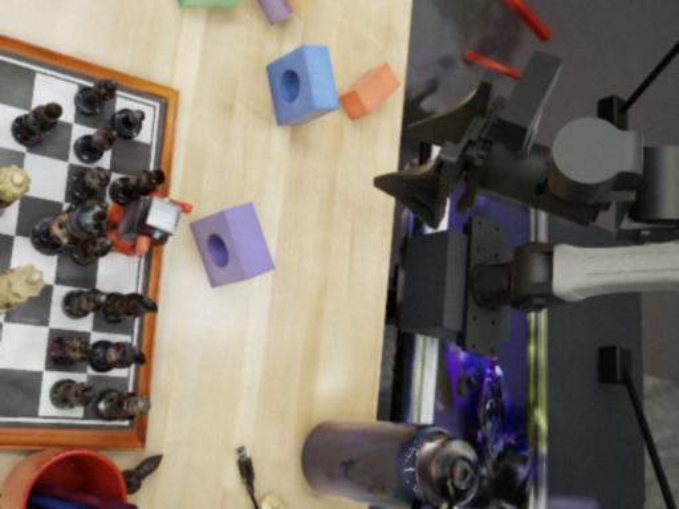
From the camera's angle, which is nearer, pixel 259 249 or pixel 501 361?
pixel 259 249

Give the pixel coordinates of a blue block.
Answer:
(308, 94)

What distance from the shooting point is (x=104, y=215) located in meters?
0.621

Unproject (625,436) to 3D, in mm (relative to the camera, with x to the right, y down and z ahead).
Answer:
(561, 358, 1506)

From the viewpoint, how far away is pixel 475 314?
1079 millimetres

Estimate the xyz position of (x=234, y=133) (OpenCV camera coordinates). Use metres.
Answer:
(-0.121, -0.139, 0.880)

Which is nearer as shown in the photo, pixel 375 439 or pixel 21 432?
pixel 21 432

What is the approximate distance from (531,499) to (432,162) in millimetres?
810

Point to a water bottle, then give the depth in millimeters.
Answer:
(386, 464), 755 millimeters

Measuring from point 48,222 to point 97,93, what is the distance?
127mm

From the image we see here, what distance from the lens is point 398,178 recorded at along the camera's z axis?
72.9cm

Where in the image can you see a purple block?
(238, 228)

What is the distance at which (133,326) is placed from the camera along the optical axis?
0.753 meters

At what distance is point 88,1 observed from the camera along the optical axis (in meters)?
0.790

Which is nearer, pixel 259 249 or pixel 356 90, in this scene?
pixel 259 249

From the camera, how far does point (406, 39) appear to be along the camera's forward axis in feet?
3.541

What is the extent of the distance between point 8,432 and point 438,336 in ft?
2.093

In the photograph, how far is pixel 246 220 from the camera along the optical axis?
78.5cm

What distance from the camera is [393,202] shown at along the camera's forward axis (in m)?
1.021

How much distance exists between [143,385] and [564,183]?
0.438 metres
